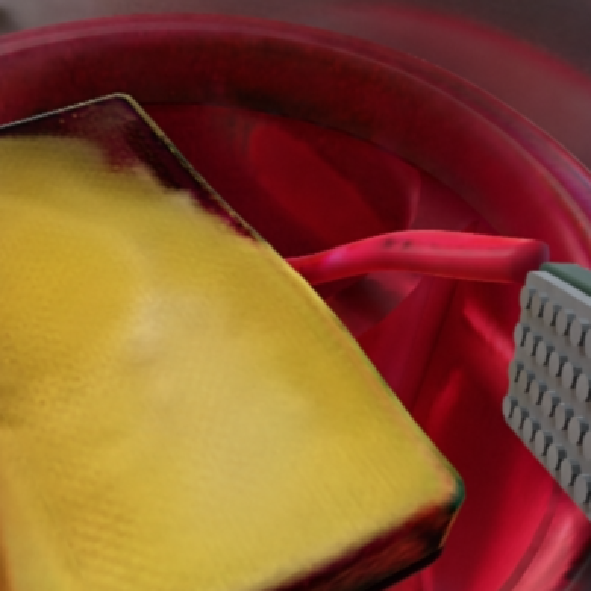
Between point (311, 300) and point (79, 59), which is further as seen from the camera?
point (79, 59)

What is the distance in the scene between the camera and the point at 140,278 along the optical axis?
0.439ft

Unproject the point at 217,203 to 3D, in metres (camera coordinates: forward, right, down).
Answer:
(0.149, -0.014, -0.017)

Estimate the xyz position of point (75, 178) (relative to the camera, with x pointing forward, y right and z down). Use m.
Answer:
(0.152, -0.041, -0.022)

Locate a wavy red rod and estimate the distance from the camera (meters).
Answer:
(356, 256), 0.152 meters

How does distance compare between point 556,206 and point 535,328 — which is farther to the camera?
point 556,206

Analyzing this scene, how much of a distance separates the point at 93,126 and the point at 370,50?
0.232ft

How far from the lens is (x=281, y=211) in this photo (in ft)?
0.724

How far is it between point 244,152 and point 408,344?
0.067 metres

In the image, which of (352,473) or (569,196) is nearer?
(352,473)

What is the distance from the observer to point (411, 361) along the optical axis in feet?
0.650

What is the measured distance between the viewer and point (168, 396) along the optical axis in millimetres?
117

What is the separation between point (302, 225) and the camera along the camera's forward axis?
221mm

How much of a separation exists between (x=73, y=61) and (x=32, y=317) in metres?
0.092

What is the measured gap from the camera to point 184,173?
15.5cm

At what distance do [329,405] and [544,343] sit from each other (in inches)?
1.23

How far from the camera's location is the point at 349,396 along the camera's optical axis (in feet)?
0.395

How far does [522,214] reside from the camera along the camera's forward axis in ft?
0.575
